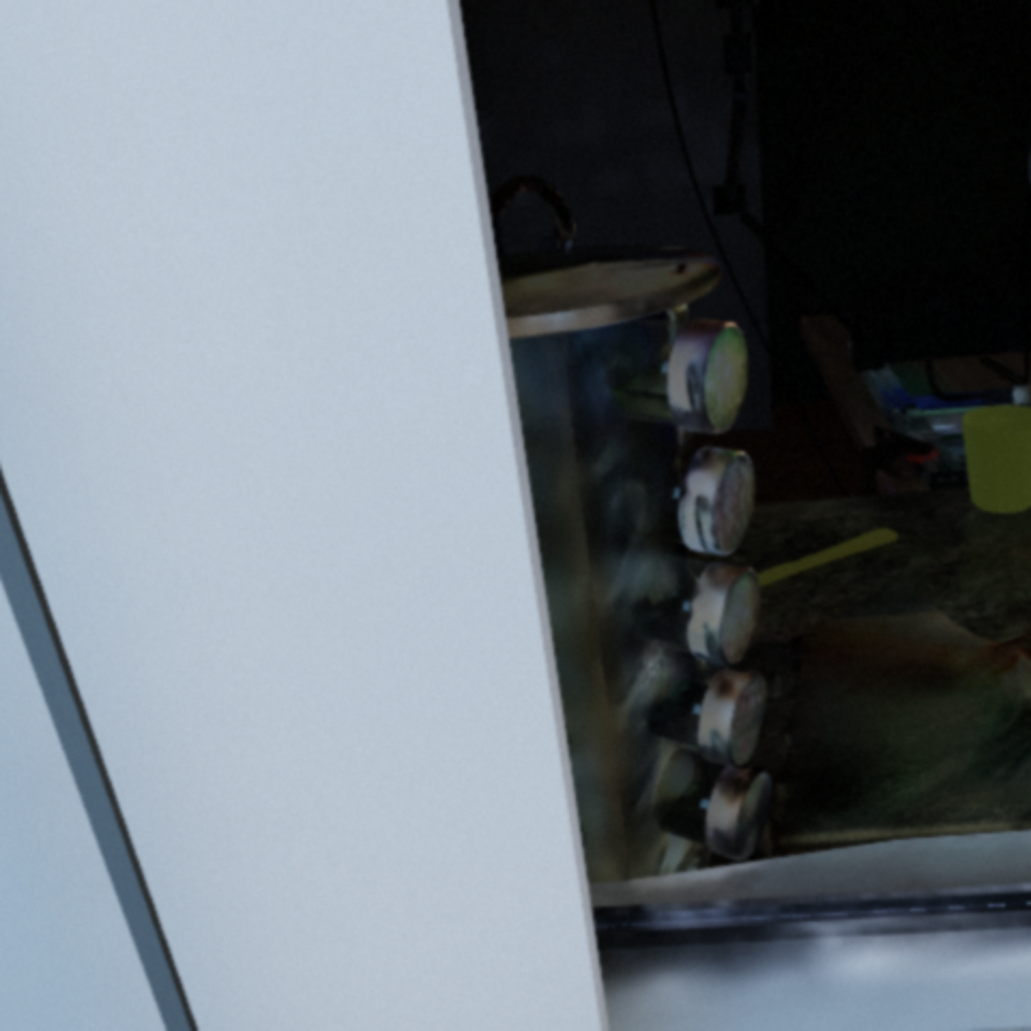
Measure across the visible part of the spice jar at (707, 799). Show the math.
Physical size ~ 5.8 cm
Edge pixels: (659, 783), (766, 819)
Size in pixels = sqrt((766 - 659)**2 + (819 - 783)**2) = 113 px
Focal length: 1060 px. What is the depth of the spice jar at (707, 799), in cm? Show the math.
Distance = focal length * physical size / size in pixels = 1060 * 5.8 / 113 = 54.4 cm
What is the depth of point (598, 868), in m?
0.53
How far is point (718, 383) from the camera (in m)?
0.43
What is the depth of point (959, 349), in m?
1.81
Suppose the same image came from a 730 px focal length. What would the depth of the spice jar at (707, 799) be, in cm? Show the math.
Distance = focal length * physical size / size in pixels = 730 * 5.8 / 113 = 37.5 cm
